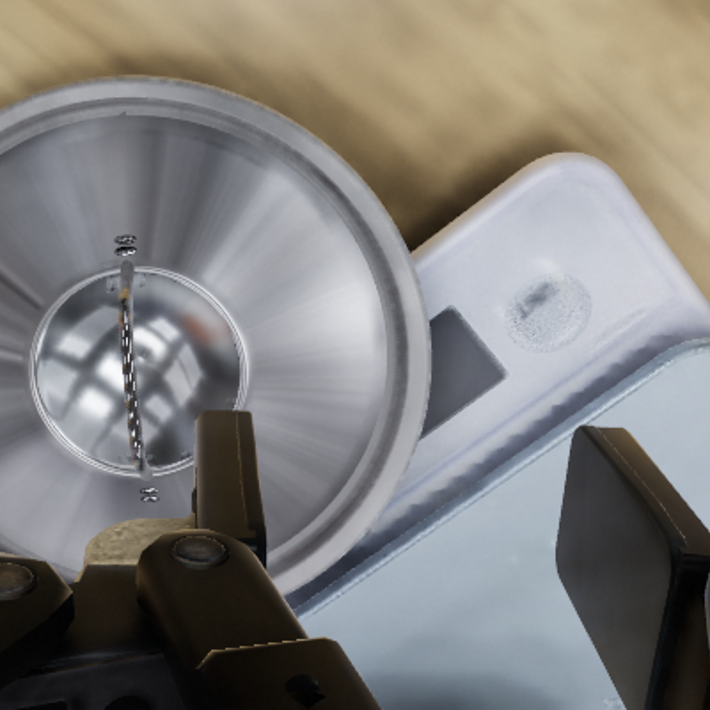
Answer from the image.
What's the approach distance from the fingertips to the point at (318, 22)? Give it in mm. 110
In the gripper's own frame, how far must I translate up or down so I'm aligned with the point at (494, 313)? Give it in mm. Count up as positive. -11
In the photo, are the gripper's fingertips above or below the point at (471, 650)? above
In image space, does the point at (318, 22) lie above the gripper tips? yep
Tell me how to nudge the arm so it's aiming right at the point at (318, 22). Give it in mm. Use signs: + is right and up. [-3, +48]
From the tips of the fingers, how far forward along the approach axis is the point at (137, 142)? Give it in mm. 103
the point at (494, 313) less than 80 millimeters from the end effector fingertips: nope
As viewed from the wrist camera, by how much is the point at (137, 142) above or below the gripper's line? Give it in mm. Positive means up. +25
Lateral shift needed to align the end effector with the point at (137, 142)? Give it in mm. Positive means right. -40
